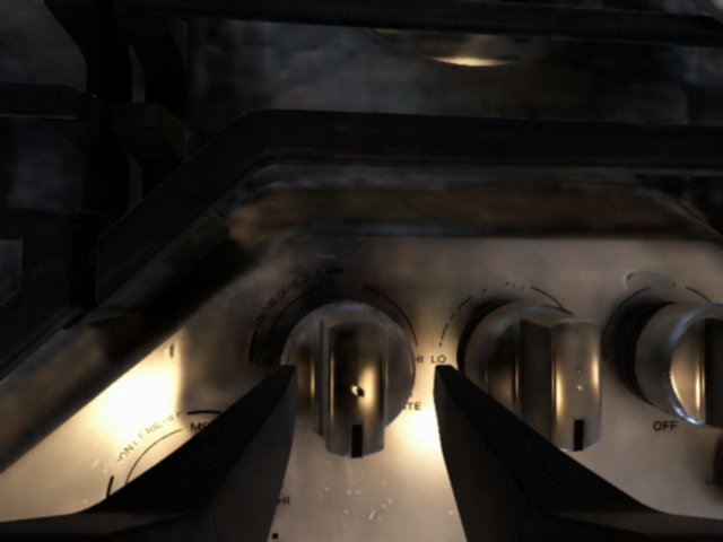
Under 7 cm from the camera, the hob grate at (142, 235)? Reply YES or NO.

NO

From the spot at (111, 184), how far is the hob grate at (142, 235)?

4.3 cm

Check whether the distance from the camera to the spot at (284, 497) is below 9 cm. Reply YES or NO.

NO

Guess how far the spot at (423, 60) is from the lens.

19.4 cm

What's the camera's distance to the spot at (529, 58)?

19.9 cm

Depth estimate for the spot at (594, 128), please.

13.0 cm

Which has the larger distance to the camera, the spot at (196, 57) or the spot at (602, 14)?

the spot at (196, 57)

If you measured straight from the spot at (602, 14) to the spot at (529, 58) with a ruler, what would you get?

6.9 cm

